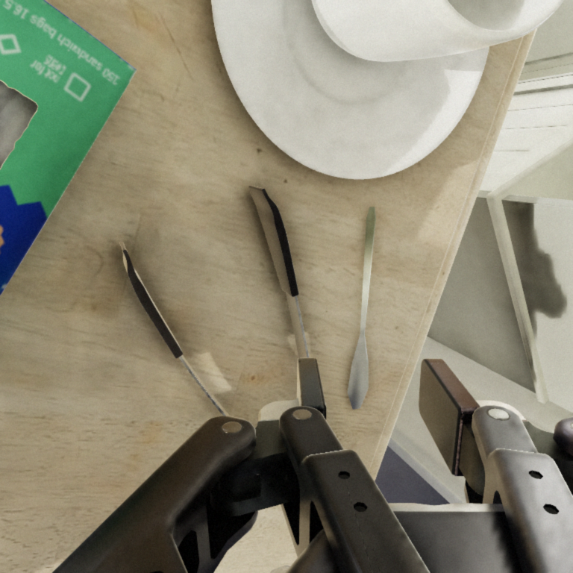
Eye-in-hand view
- tool tip to the metal utensil along axis: 17 cm.
- fingertip-to-pixel (27, 132) lateral offset: 12 cm left.
- fingertip-to-pixel (364, 265) distance: 17 cm.
- pixel (0, 24) side relative to gripper (left/right): Left.
- estimated depth of pixel (0, 24): 15 cm.
- pixel (27, 132) distance from viewpoint: 16 cm.
